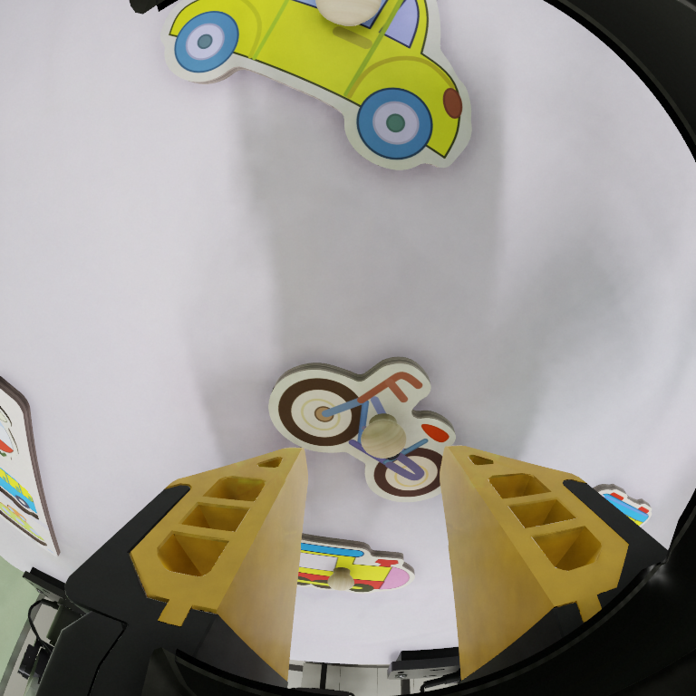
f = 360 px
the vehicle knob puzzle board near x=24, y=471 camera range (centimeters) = 14.0
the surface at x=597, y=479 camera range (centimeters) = 12.3
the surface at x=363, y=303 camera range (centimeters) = 9.0
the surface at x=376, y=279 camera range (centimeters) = 8.7
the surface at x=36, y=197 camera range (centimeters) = 7.6
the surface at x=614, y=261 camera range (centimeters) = 8.0
